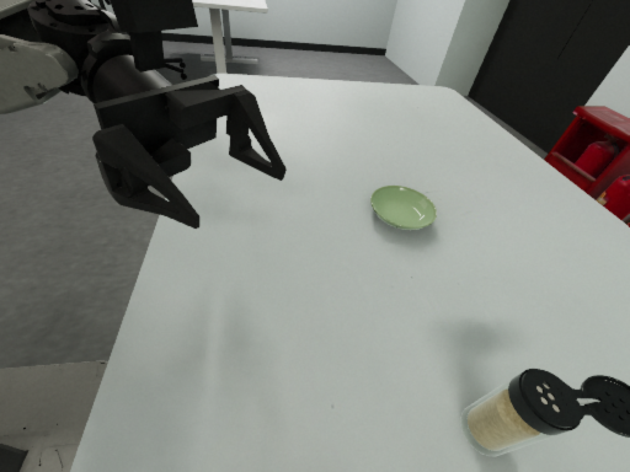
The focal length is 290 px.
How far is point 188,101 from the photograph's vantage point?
0.232 m

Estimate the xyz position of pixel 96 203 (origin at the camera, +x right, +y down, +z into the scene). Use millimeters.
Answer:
(-1163, -174, 1566)

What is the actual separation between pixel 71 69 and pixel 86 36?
0.102 feet

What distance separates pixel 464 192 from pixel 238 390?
1.578ft

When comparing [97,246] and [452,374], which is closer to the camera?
[452,374]

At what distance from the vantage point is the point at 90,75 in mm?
239

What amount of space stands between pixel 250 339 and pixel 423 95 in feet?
2.889

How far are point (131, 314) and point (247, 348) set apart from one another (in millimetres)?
129

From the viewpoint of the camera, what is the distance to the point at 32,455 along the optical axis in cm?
63.9

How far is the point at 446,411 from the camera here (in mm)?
268

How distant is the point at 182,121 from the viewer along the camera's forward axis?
23.3 cm

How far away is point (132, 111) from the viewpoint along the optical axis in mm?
219

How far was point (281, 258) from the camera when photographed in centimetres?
37.7

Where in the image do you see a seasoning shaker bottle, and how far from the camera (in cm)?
(542, 396), 19.3 cm

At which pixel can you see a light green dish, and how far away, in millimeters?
[402,215], 455 millimeters

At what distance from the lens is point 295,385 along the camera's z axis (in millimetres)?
271

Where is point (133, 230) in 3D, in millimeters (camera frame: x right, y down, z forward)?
(-899, -27, 1455)

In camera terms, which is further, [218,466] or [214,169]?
[214,169]

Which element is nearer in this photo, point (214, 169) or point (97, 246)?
point (214, 169)
